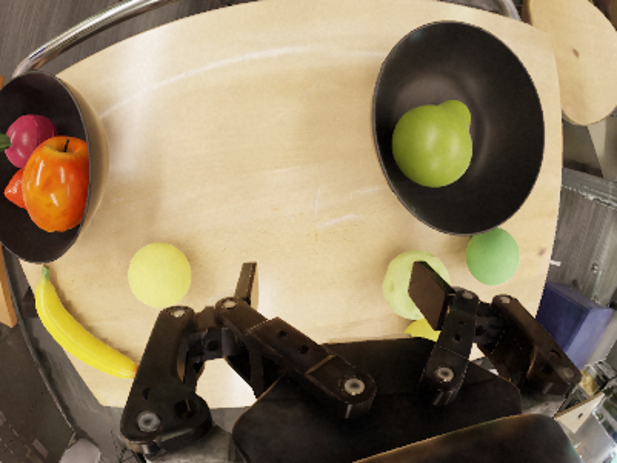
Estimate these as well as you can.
What is the lateral distance, with direction, from the gripper tips to the yellow ball near 154,285 in millimeters? Use a full sentence.
Lining my fingers up with the yellow ball near 154,285 takes a sideways move of 132 mm to the left.
Approach-axis distance from fingertips to the green pear near 434,129, please. In millimeters, please. Use a full sentence.
To be level with the green pear near 434,129, the gripper must still advance 40 mm.
How much up or down, in end-effector terms, separates the jaws' aim from the green pear near 434,129 in millimeters? Use a full sentence.
In the eye-in-hand camera, the up/down gap between the gripper's aim and the green pear near 434,129 is 84 mm up.
From where the fingers are now, what move reaches the red radish near 26,136? Give all three directions. In millimeters, please. Use a full sentence.
The end effector reaches the red radish near 26,136 with its fingertips after moving 248 mm to the left, 103 mm up and 50 mm forward.
In your own frame, how far and which ways do you need to move to touch the yellow banana near 113,359 in millimeters? Use a full sentence.
To touch the yellow banana near 113,359, the robot must shift its gripper 236 mm to the left, 158 mm down and 79 mm forward.
Say the move that gets the fingers lined up with the point at 68,237. In millimeters, please. Use a full sentence.
Along its own axes, the gripper should go toward the point at 68,237 by 234 mm to the left and 1 mm up.
my fingertips and the green ball near 485,256, less than 100 mm apart?
no
Does the point at 416,223 lie closer than 100 mm to the tips of the claw?
no
